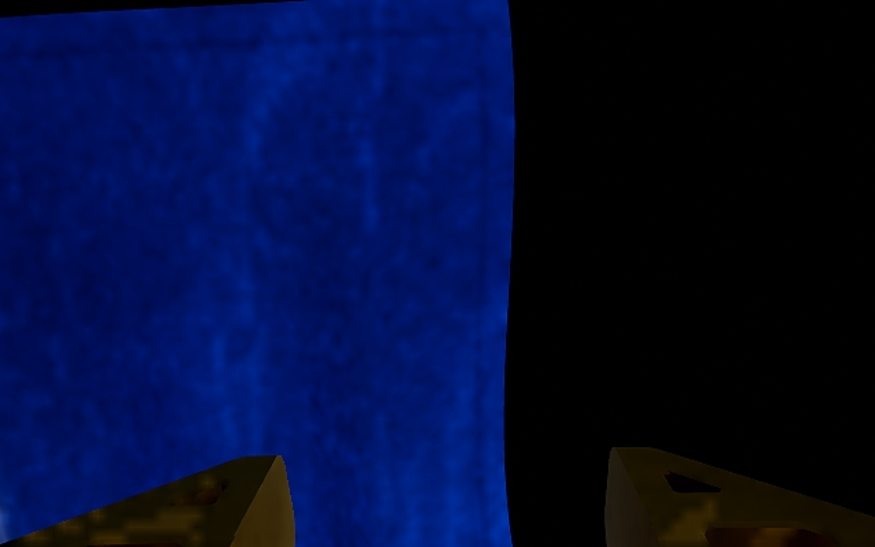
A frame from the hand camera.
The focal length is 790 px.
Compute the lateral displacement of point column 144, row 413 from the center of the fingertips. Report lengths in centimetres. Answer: 4.7 to the left
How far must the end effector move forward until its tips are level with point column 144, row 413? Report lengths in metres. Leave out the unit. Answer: 0.023
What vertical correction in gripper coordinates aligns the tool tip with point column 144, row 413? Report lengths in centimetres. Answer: 1.1 down
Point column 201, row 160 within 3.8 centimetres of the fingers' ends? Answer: Nope.
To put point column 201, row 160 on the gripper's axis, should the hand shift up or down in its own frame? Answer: up
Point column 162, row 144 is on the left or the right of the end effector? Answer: left
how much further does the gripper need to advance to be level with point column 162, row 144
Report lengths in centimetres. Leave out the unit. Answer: 4.1
